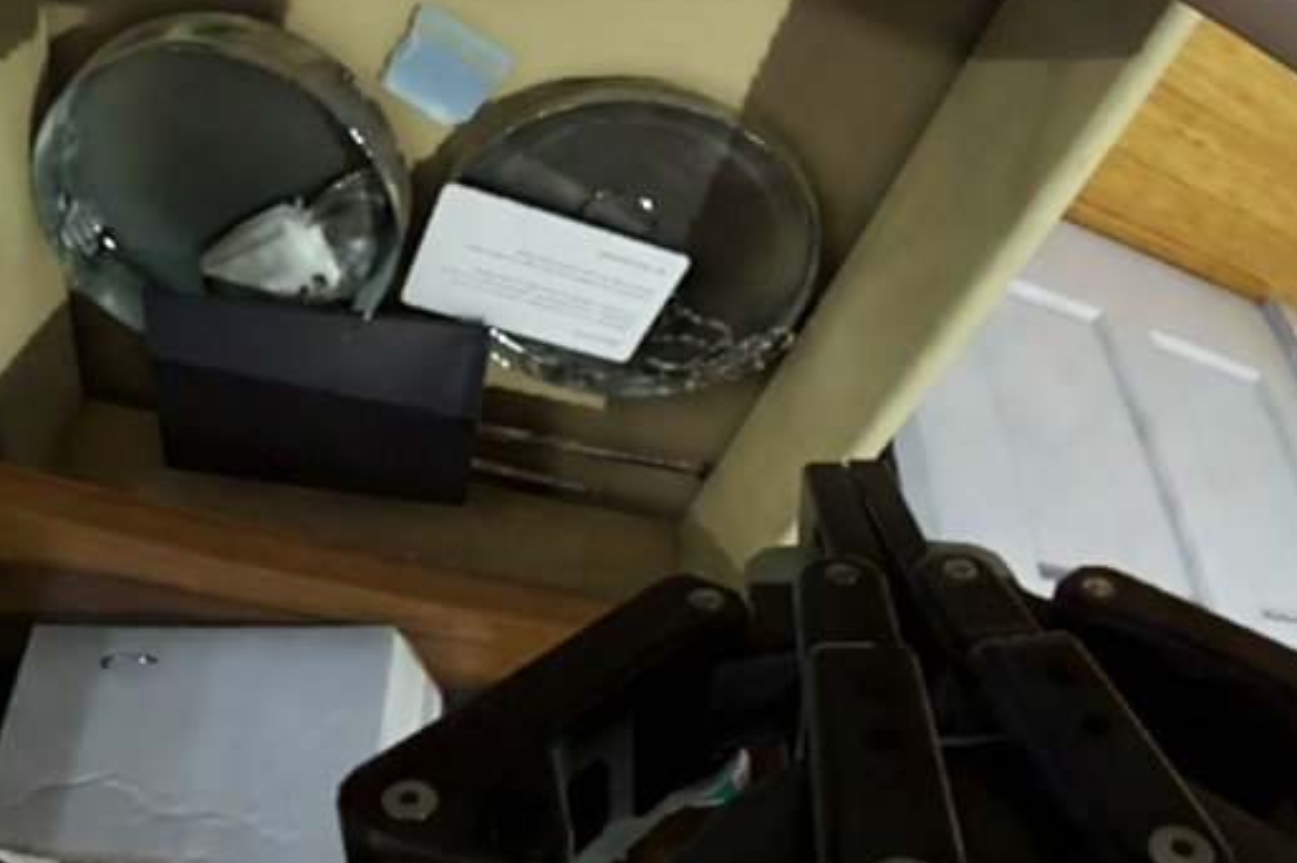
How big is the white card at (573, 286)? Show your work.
Physical size: about 8.5 cm
Edges: (424, 241), (656, 312)
Size in pixels = sqrt((656 - 424)^2 + (312 - 241)^2) = 243 px
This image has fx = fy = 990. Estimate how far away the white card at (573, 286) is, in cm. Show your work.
Depth = focal length * physical size / size in pixels = 990 * 8.5 / 243 = 34.6 cm
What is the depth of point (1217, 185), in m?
1.461
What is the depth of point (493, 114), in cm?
29.4
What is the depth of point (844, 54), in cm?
27.9
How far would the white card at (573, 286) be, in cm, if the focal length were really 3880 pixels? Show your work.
Depth = focal length * physical size / size in pixels = 3880 * 8.5 / 243 = 135.7 cm
